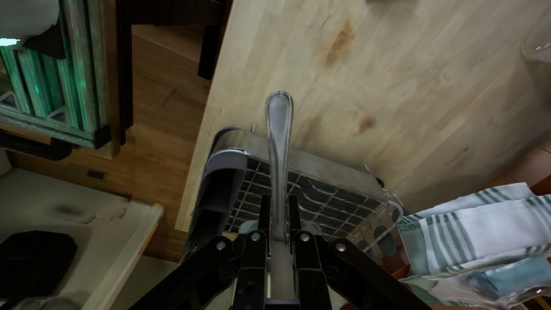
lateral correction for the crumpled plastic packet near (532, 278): right by 36.7 centimetres
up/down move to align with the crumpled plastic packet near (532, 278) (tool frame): down by 17.8 centimetres
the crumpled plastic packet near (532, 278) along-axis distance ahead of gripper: 6.1 centimetres
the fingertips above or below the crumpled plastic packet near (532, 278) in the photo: above
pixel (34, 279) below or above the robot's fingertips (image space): below
